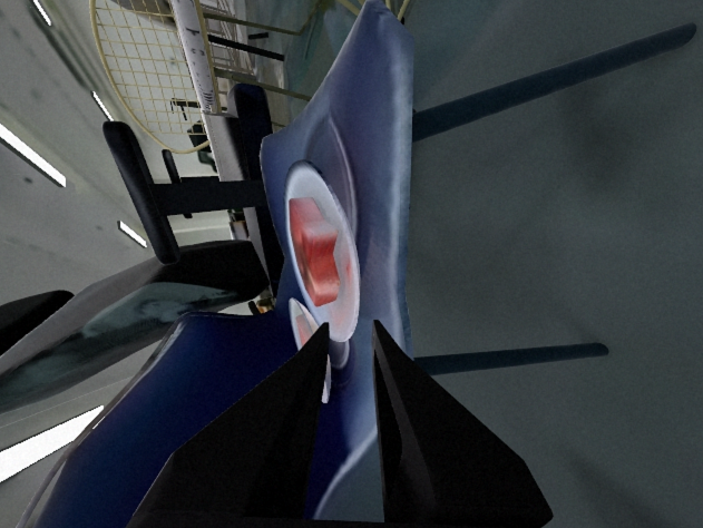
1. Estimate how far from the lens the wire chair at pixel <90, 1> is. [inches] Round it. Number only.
26
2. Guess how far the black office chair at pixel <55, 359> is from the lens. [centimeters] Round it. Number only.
38
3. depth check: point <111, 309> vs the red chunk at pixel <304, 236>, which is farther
point <111, 309>
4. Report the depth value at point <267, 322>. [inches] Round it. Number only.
19
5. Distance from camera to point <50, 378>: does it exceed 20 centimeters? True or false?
true
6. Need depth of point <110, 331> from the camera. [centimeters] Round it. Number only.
40
